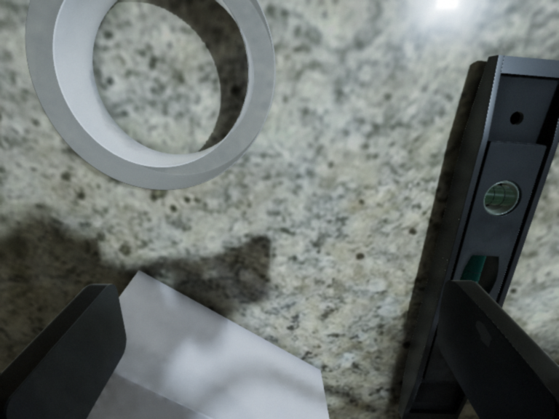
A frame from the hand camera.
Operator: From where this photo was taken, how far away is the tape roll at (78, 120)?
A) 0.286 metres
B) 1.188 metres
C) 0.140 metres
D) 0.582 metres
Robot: C
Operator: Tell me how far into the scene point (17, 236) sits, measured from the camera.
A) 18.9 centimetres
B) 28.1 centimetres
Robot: A
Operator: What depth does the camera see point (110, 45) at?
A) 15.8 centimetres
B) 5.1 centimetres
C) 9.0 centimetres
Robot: A
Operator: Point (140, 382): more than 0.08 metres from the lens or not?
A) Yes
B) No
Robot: A
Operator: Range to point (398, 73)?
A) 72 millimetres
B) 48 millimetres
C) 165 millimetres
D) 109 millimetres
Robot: C
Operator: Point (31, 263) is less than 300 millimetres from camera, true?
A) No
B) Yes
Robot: B
